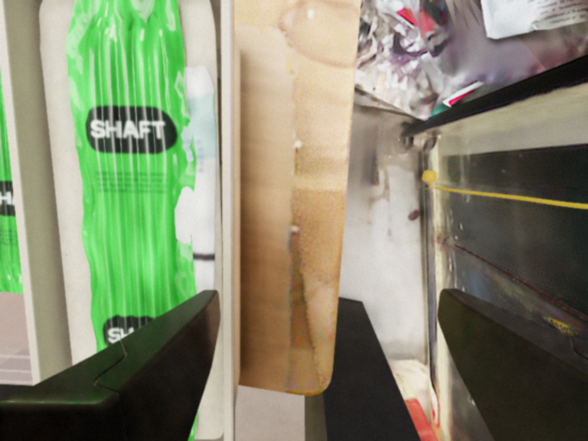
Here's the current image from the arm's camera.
In this image, the depth of the white printed packet at pixel [188, 207] is roughly 203 mm.
The distance separating the spot at pixel [179, 207] and the white printed packet at pixel [188, 207] is roughly 5 mm.
Between the spot at pixel [161, 67] and the spot at pixel [339, 79], the object deeper in the scene is the spot at pixel [339, 79].
Seen from the camera, the spot at pixel [285, 17] lies at a depth of 255 mm.
Between the spot at pixel [295, 315] and the spot at pixel [179, 207], the one that comes first in depth is the spot at pixel [179, 207].
The camera sees the spot at pixel [202, 226] at a depth of 205 mm.
